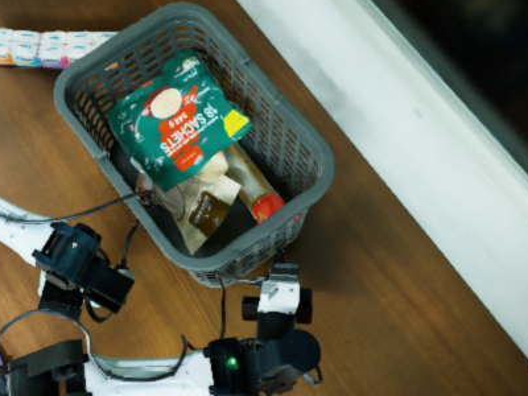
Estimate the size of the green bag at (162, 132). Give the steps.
Real size ~ 19.6 cm
Edges: (129, 159), (220, 87)
Size in pixels = sqrt((220 - 129)**2 + (159 - 87)**2) = 116 px
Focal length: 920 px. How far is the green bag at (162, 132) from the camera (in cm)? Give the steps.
Depth = focal length * real size / size in pixels = 920 * 19.6 / 116 = 155.4 cm
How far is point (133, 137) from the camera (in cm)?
155.5
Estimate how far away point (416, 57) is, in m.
1.37
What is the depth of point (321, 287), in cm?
162.2
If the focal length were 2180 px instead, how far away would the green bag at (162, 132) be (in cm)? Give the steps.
Depth = focal length * real size / size in pixels = 2180 * 19.6 / 116 = 368.3 cm
